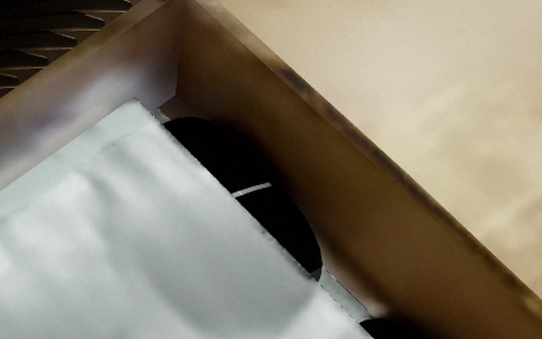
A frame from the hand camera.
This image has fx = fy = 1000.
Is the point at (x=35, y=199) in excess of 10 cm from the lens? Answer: Yes
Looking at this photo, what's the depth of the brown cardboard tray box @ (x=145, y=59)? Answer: 25.0 cm
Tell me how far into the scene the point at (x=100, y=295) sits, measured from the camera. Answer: 23.4 cm
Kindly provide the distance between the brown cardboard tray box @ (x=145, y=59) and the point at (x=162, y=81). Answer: 1.6 cm
